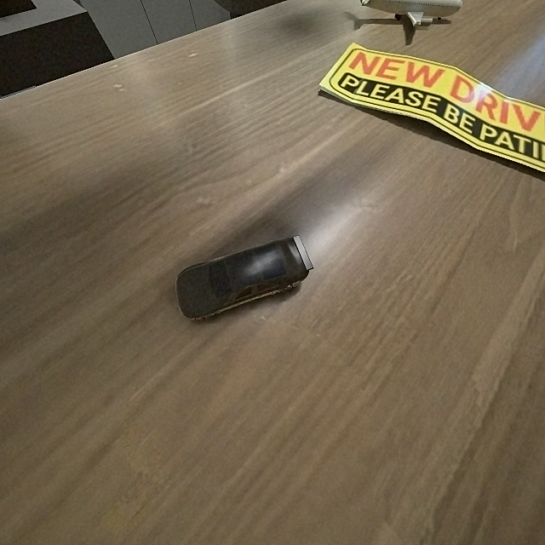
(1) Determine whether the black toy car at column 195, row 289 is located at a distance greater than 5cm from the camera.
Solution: Yes.
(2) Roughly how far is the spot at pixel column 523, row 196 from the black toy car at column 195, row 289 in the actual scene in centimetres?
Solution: 25.6cm.
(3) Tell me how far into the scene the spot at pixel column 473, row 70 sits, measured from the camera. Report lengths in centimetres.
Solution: 18.2cm.
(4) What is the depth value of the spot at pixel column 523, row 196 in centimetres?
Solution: 12.7cm.
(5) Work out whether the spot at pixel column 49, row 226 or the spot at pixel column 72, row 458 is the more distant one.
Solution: The spot at pixel column 49, row 226.
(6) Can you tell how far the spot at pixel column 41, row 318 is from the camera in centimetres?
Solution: 8.6cm.
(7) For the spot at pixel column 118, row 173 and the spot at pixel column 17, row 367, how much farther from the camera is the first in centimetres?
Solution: 3.8cm.
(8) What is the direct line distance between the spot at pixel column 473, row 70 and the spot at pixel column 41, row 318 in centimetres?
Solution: 45.2cm.
